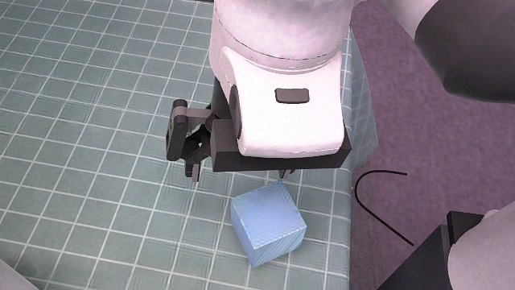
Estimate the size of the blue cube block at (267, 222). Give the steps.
Real span ≈ 9.3 cm
Endpoints: (253, 190), (282, 254)
Apparent span = √((282 − 253)² + (254 − 190)²) = 70 px
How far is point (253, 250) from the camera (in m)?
0.502
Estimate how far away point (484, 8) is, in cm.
19.7
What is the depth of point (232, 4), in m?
0.251
